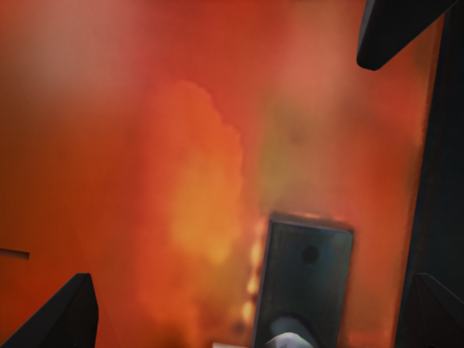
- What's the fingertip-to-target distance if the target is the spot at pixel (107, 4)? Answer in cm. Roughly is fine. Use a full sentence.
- The straight-line distance between the gripper tips and the spot at pixel (107, 4) is 14 centimetres.
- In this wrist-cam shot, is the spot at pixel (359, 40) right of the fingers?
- Yes.
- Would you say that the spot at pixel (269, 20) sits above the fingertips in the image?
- Yes.
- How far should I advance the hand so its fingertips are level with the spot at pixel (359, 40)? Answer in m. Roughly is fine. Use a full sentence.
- The forward distance from the fingertips along the tool axis to the spot at pixel (359, 40) is 0.03 metres.
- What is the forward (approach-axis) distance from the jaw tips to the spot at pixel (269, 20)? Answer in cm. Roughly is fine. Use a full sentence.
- The spot at pixel (269, 20) lies ahead of the gripper tips, along the gripper axis, by 13 centimetres.
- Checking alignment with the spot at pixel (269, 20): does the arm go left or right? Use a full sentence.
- Aligning the TCP with the spot at pixel (269, 20) requires a shift to the right.
